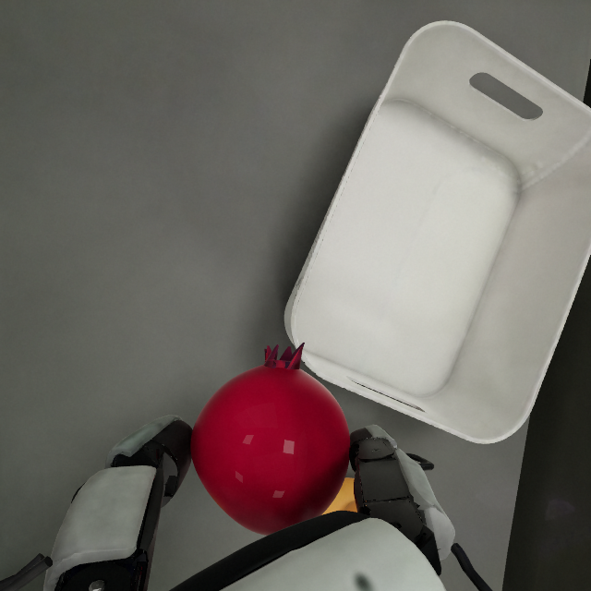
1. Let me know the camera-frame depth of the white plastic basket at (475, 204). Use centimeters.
39.1 cm
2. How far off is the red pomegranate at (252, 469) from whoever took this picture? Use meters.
0.159 m
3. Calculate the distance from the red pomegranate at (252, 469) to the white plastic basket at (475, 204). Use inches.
13.6 in
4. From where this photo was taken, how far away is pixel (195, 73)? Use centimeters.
33.6 cm
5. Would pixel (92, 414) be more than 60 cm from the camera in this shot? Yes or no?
no
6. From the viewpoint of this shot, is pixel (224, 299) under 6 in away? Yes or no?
no
